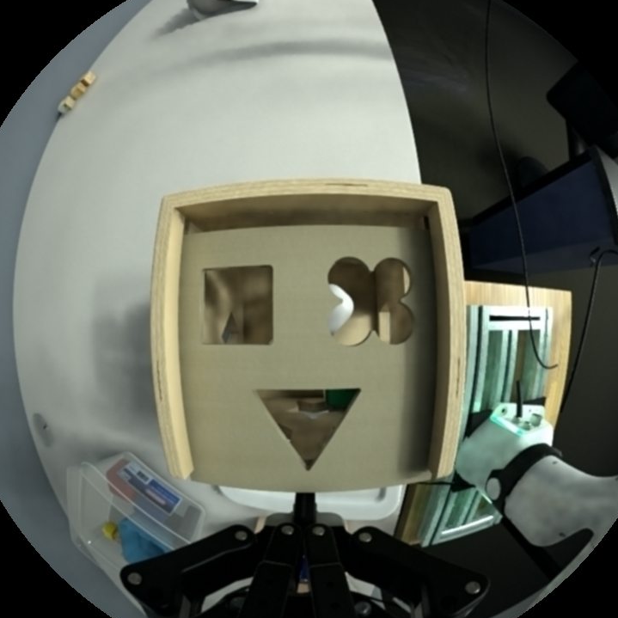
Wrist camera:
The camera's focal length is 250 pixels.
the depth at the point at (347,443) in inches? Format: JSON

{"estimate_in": 4.1}

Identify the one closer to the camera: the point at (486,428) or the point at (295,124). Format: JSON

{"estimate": "point at (295,124)"}

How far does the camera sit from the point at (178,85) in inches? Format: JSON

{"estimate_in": 10.1}

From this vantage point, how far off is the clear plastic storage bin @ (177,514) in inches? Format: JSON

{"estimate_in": 8.2}

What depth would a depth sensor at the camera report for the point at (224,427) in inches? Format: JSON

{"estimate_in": 4.1}

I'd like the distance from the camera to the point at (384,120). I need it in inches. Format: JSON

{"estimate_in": 9.7}

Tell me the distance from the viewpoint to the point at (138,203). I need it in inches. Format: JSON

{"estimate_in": 10.1}

